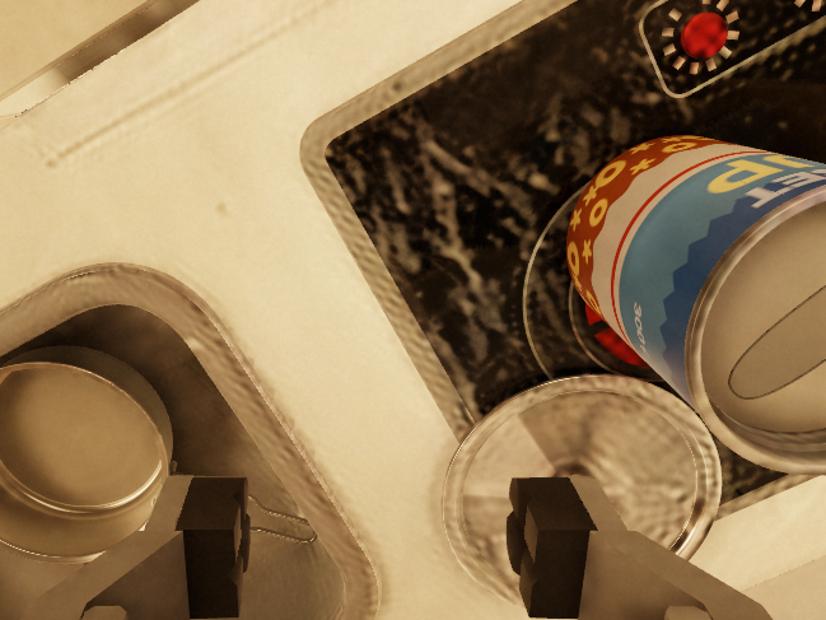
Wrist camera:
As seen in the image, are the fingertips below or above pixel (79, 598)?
Above.

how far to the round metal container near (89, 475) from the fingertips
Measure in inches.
9.0in.

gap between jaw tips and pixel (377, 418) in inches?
4.3in.

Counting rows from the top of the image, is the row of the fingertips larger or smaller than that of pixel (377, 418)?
Larger.

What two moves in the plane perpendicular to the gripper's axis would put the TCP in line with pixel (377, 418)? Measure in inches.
Right: 0.2in and down: 1.6in.

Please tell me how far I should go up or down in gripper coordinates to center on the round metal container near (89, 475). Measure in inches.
Down: 4.1in.

